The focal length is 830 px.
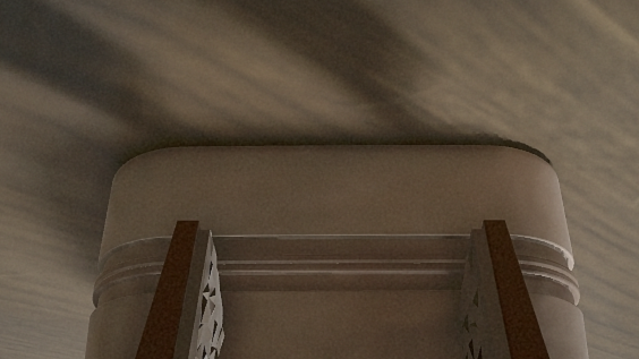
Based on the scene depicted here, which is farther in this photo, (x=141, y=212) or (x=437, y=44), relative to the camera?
(x=141, y=212)

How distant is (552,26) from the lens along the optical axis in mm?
135

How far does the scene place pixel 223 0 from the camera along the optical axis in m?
0.130

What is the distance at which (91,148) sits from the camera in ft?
0.556

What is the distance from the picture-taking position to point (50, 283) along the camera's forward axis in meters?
0.234

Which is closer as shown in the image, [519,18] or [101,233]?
[519,18]

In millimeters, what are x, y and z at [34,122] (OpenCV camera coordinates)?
(-55, -11, 161)

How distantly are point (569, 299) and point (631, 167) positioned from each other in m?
0.037

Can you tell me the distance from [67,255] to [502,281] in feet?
0.436

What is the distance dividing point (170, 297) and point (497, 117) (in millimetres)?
74

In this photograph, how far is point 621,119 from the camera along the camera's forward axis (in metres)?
0.159

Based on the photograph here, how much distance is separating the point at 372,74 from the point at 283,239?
35 millimetres

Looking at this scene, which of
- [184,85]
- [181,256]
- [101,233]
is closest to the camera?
[181,256]

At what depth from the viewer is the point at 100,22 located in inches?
5.30

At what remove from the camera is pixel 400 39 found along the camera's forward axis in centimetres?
13.8

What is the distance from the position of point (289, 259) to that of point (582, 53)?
0.208 feet

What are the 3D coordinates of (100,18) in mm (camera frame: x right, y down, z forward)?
(-35, -26, 134)

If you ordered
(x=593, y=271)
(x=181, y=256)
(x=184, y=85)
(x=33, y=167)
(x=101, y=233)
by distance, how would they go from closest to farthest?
(x=181, y=256)
(x=184, y=85)
(x=33, y=167)
(x=101, y=233)
(x=593, y=271)

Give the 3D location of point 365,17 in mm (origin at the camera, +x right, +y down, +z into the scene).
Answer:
(7, -26, 133)

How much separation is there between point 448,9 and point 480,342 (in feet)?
0.171

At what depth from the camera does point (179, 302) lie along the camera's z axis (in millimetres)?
120

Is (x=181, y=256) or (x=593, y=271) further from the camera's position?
(x=593, y=271)

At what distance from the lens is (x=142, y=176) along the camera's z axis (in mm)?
165
